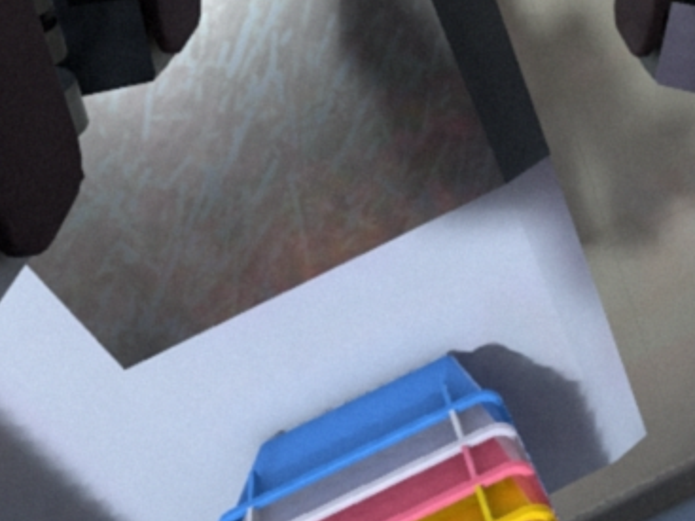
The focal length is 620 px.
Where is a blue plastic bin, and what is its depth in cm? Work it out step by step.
Location: (285, 468)
Endpoints: (240, 495), (485, 390)
Size in the image = sqrt((485 - 240)^2 + (495 - 390)^2) = 267 px
True size ≈ 16.7 cm
Depth = focal length * true size / size in the image = 620 * 16.7 / 267 = 38.8 cm
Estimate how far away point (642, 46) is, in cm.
11.6
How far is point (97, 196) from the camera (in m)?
0.339
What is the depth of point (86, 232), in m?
0.346
